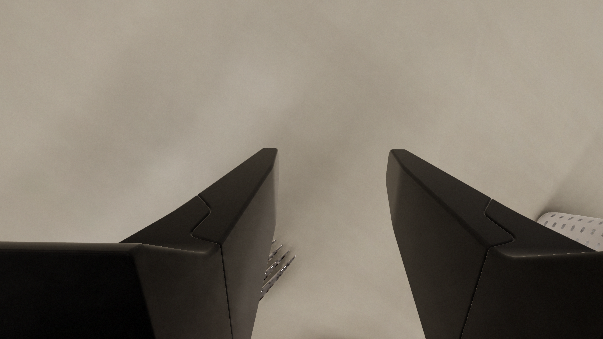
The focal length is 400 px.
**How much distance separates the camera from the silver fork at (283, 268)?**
It's about 0.255 metres away.

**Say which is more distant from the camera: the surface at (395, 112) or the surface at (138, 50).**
The surface at (395, 112), I'd say.

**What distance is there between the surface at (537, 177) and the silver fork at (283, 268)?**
Estimated: 0.216 metres.

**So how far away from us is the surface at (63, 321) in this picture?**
The depth is 0.040 metres.

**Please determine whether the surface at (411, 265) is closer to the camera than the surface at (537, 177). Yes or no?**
Yes.

